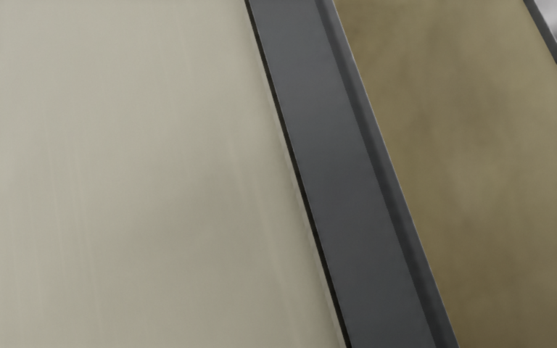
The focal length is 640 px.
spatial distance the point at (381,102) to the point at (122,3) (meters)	0.244
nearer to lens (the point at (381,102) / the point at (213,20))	point at (213,20)
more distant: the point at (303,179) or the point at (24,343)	point at (24,343)
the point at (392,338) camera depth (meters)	0.104
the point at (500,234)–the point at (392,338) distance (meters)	0.257
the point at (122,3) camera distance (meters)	0.182
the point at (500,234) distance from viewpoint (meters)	0.341
